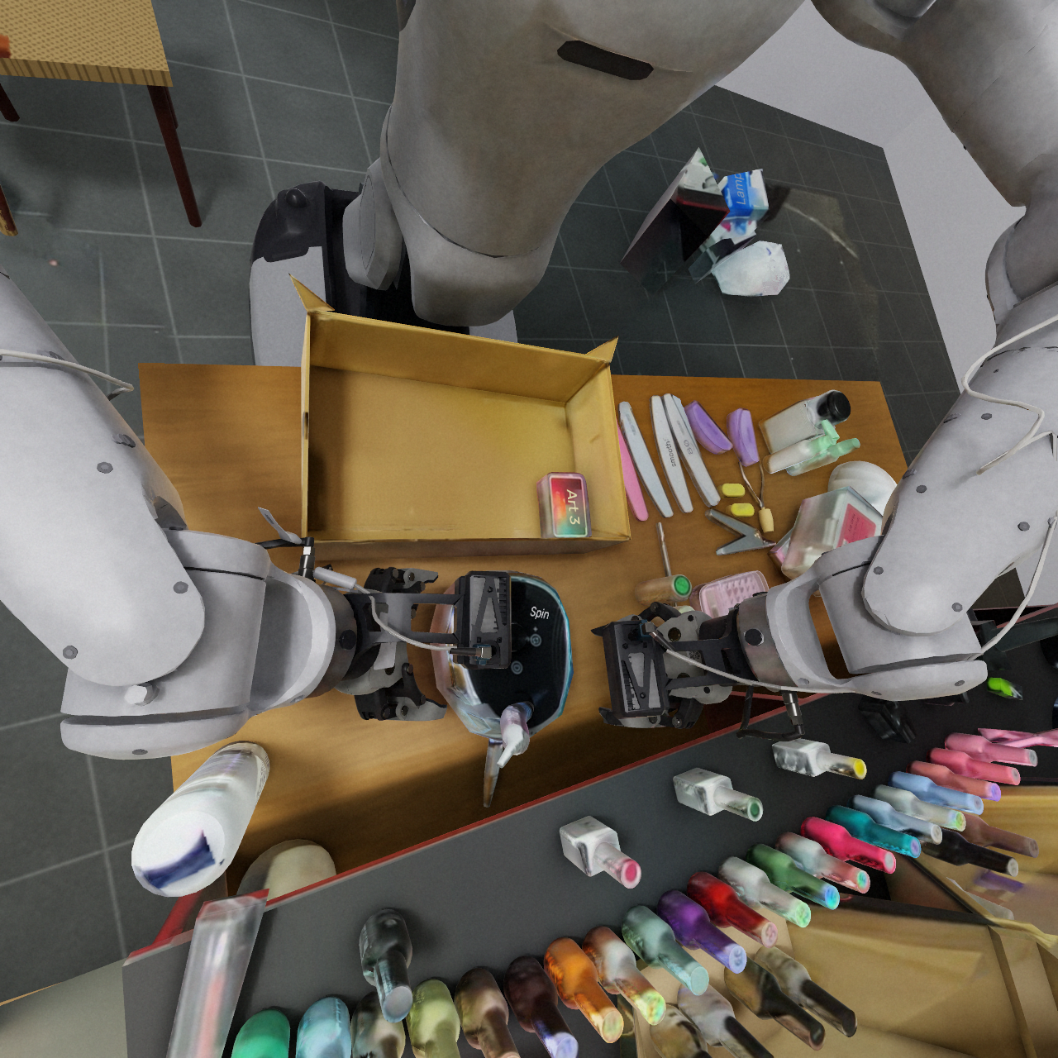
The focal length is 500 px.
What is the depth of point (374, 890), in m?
0.336
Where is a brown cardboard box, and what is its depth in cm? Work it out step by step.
Position in the image: (383, 459)
Edge pixels: (301, 416), (614, 408)
Size in the image = √((614 − 301)² + (416 − 408)²) = 313 px
Real size ≈ 35.9 cm
Depth = focal length × real size / size in the image = 500 × 35.9 / 313 = 57.3 cm
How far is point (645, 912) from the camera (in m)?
0.388
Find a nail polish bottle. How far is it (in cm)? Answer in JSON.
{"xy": [598, 941], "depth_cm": 36.7}
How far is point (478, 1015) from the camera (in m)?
0.311
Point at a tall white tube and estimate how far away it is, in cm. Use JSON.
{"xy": [190, 837], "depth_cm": 28.4}
